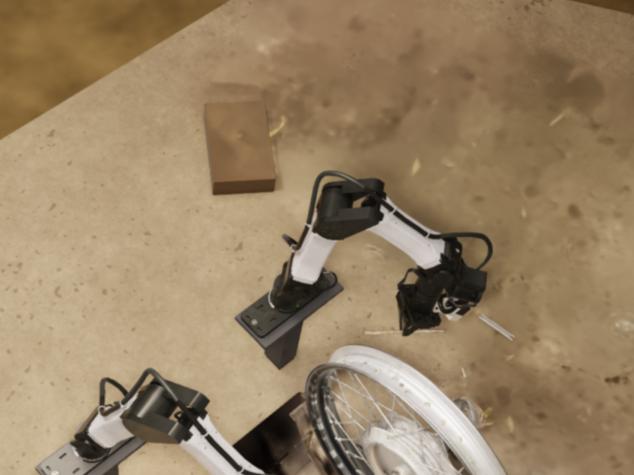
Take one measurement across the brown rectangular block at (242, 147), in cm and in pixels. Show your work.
Physical size ≈ 15.3 cm
Edges: (207, 151), (270, 144)
Size in pixels = sqrt((270 - 207)^2 + (151 - 144)^2) = 63 px
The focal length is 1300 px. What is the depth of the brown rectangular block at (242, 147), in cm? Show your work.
Distance from the camera = focal length * physical size / size in pixels = 1300 * 15.3 / 63 = 315.7 cm
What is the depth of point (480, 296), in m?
2.578
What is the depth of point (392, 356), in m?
2.287
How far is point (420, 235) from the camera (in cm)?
244.5
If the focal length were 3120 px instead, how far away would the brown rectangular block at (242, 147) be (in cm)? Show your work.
Distance from the camera = focal length * physical size / size in pixels = 3120 * 15.3 / 63 = 757.7 cm
